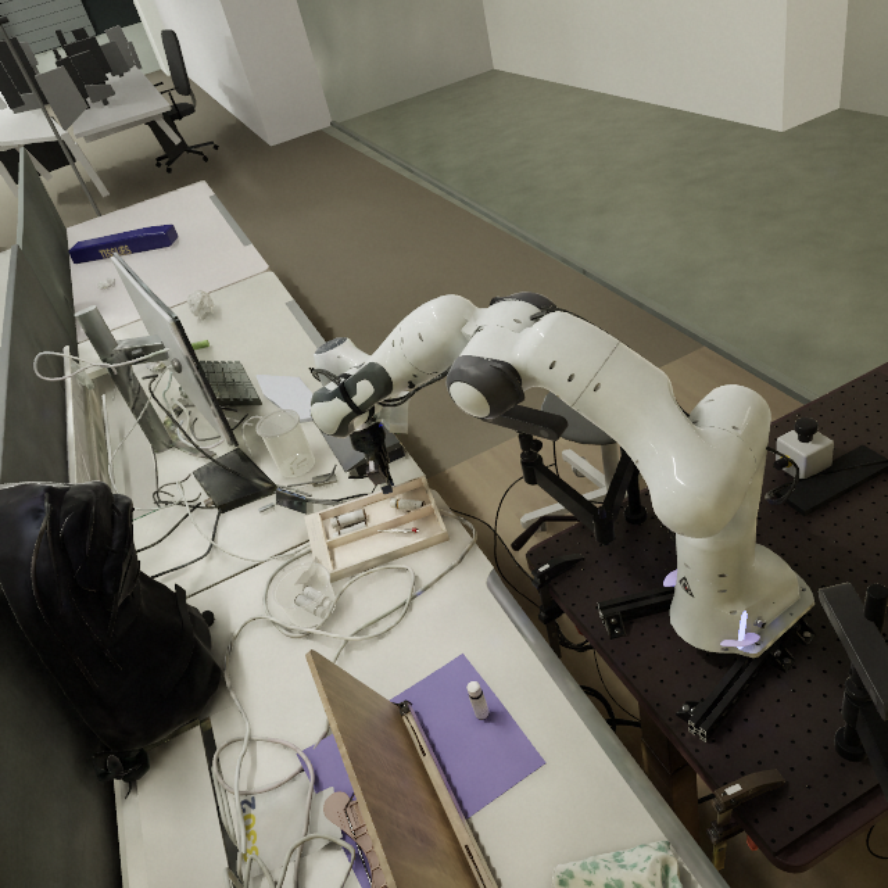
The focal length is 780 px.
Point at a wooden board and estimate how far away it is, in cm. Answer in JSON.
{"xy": [433, 844], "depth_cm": 102.2}
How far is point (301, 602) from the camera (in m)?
1.55
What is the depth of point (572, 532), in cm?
152.3
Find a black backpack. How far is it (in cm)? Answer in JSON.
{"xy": [65, 588], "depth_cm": 118.5}
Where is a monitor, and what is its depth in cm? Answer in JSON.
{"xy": [163, 318], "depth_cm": 177.1}
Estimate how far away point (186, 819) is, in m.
1.26
